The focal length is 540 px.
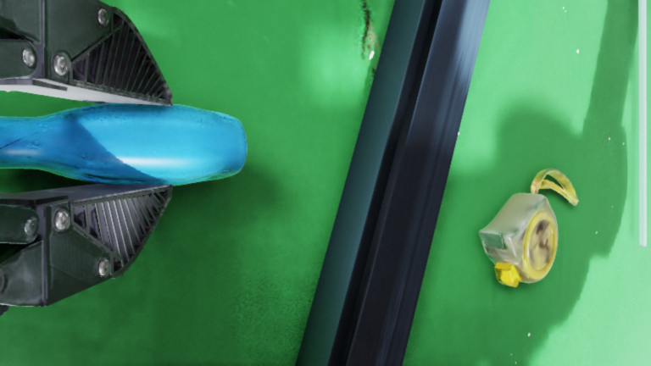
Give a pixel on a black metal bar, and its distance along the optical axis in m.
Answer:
(381, 341), 0.287 m

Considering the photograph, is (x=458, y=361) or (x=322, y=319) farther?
(x=458, y=361)

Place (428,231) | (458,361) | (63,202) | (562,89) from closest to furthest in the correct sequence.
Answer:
(63,202) → (428,231) → (458,361) → (562,89)

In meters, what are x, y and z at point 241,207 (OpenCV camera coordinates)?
(-0.040, 0.011, 0.257)

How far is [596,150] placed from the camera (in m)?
0.53

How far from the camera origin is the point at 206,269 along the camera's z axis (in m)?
0.25

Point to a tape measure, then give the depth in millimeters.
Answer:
[521, 224], 386 millimeters

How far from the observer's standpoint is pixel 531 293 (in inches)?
17.96

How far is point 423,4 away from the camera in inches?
11.89

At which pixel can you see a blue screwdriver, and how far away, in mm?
(147, 154), 180 mm

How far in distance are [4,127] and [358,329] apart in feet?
0.60

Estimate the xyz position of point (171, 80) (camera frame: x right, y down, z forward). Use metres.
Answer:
(-0.065, -0.043, 0.230)

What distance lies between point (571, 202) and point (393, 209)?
0.865ft

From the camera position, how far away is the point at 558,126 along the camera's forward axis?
47.0 cm

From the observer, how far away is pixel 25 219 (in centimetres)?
12.0

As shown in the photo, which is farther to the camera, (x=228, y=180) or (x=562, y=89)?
(x=562, y=89)

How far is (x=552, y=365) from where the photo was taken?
0.49 metres

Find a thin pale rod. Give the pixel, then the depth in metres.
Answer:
[642,105], 0.571 metres

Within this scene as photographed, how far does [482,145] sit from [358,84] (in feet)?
0.43

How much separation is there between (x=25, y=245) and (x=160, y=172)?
2.62 inches

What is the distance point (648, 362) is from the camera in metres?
0.67
